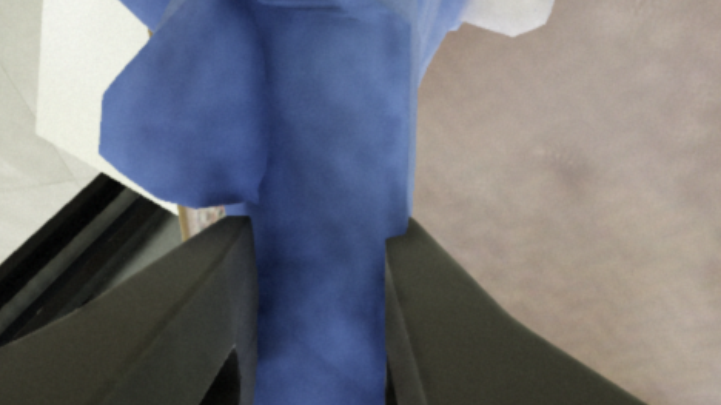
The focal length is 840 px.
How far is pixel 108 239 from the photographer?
0.787 metres

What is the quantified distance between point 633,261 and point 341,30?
28.8 centimetres

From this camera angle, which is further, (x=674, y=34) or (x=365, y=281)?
(x=674, y=34)

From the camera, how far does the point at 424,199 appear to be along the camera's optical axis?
0.359 metres

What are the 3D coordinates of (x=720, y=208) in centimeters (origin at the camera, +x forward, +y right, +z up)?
(30.6, 13.1, -0.2)

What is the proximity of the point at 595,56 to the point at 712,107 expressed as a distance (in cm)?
4.3

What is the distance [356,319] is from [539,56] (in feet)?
0.768

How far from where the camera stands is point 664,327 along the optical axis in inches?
13.71

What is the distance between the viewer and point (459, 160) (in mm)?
340

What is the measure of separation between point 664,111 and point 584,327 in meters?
0.114

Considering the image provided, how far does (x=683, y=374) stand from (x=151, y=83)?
33.6 centimetres

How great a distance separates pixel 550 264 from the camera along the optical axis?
0.353 metres

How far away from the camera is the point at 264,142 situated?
8.2 cm

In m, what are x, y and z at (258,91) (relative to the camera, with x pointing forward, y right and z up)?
(0.080, -0.010, 0.010)

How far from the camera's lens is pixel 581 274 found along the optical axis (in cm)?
34.9

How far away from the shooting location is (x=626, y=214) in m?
0.323

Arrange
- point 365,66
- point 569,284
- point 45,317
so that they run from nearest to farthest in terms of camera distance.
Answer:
1. point 365,66
2. point 569,284
3. point 45,317

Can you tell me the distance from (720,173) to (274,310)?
0.249 m

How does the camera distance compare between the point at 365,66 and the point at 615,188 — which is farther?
the point at 615,188

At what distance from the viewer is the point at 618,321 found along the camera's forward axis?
356 mm

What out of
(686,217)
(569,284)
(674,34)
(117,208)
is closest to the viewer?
(674,34)

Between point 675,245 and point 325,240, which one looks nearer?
point 325,240

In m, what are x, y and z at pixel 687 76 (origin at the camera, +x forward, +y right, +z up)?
(0.281, 0.110, 0.042)
